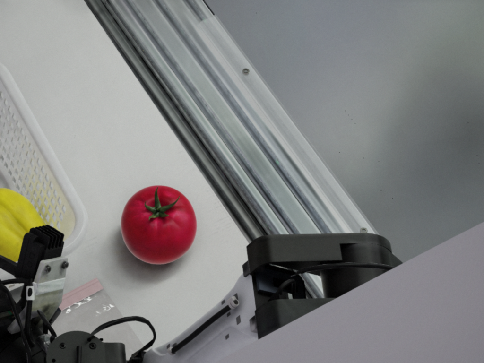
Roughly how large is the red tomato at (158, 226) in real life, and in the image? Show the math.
Actual size ≈ 8.3 cm
Endpoints: (158, 185), (158, 264)
Size in pixels = 264 - 185 = 79 px
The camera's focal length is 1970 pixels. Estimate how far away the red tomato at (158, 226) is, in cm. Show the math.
Depth = focal length × actual size / size in pixels = 1970 × 8.3 / 79 = 207.0 cm
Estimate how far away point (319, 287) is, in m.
2.04
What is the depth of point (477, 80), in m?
2.19
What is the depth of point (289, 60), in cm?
219.5
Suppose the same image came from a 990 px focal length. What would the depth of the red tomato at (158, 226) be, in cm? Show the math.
Depth = focal length × actual size / size in pixels = 990 × 8.3 / 79 = 104.0 cm
